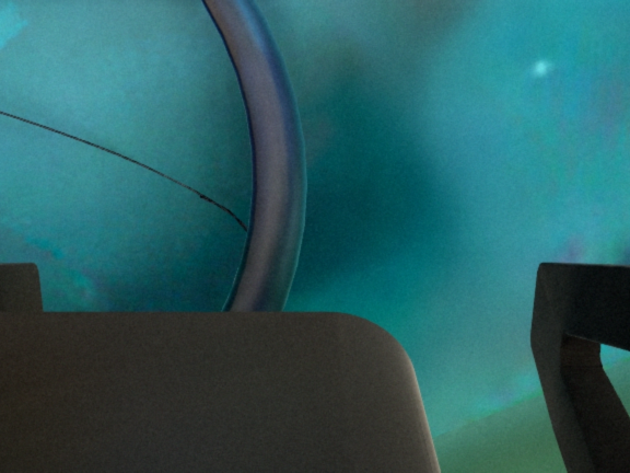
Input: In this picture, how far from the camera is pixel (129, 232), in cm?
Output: 24.9 cm
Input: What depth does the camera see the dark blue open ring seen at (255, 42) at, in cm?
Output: 19.5 cm
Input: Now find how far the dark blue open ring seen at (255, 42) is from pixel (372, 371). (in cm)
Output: 15.6 cm
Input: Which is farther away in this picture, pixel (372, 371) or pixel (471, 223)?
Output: Pixel (471, 223)
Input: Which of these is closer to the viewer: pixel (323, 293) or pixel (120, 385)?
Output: Pixel (120, 385)
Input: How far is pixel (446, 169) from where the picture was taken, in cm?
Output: 24.6 cm
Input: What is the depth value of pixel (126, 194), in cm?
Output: 24.5 cm
